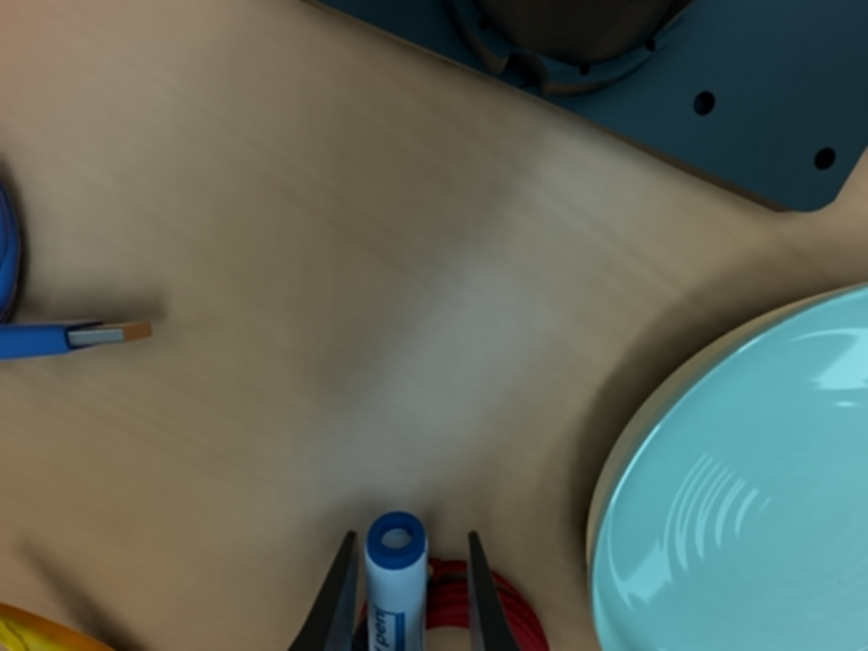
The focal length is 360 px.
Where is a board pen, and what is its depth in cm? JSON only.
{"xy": [395, 628], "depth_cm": 10.4}
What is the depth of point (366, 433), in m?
0.127
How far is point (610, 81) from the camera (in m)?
0.092
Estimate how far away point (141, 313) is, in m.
0.115
